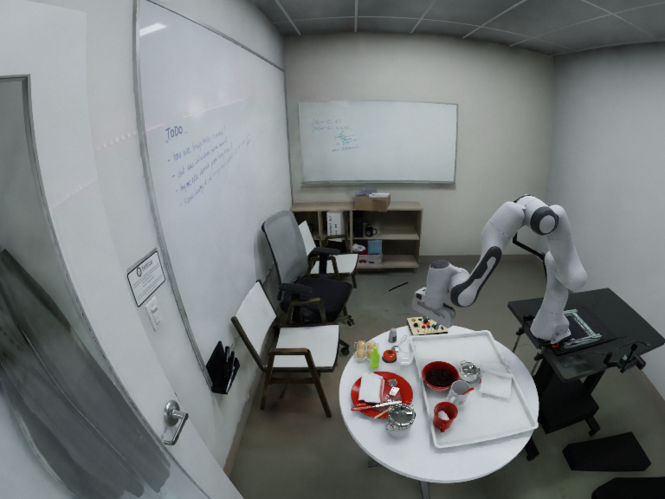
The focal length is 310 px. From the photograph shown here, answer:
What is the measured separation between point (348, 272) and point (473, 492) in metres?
2.026

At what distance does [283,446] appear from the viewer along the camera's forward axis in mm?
1636

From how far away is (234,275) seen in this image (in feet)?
5.790

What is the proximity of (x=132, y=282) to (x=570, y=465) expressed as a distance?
2502 mm

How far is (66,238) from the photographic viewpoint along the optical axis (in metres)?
0.467

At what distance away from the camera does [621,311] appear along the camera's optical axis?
4.052 ft

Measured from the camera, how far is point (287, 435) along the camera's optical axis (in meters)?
1.717

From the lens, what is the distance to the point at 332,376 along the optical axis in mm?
2202

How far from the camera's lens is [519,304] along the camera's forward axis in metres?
1.449

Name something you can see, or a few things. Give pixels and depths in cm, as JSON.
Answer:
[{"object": "clear measuring cup", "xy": [405, 356], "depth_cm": 130.1}, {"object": "white napkin", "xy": [500, 379], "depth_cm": 114.3}, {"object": "office chair", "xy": [284, 231], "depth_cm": 236.2}, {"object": "red plate", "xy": [408, 393], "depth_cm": 115.0}]

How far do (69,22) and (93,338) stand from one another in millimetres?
715

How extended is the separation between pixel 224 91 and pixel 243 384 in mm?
1814

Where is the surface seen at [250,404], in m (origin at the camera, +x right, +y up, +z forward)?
(-0.574, -1.084, 1.922)

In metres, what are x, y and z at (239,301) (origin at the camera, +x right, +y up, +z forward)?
(-0.579, -0.326, 1.836)

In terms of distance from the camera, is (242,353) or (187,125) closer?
(187,125)

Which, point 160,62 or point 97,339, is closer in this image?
point 97,339

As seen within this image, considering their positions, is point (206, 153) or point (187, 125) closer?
point (187, 125)

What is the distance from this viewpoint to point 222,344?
61.18 inches
